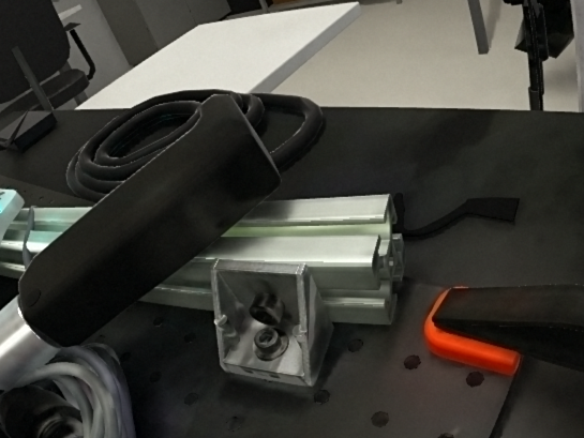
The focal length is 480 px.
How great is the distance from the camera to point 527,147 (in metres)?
0.26

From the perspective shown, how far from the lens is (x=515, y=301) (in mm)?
146

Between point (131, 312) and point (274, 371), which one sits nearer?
point (274, 371)

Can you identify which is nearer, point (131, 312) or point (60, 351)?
point (60, 351)

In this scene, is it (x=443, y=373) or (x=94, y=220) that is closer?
(x=443, y=373)

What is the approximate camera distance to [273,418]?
0.577 feet

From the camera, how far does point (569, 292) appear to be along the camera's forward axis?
0.437 ft

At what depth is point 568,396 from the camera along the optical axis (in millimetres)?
150

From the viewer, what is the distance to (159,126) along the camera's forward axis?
1.545 ft

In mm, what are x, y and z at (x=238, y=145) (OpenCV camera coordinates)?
(-20, -28, 181)

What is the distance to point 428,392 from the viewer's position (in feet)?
0.53

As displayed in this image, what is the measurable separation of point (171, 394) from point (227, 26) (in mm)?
893

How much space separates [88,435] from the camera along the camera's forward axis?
6.35 inches

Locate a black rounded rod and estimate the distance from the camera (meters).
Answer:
(74, 277), 0.173 meters

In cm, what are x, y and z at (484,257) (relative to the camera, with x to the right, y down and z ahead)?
(8.9, 2.0, 21.3)

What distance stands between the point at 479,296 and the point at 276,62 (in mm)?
574

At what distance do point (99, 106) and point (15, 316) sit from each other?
28.78 inches

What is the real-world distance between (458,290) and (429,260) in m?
0.06
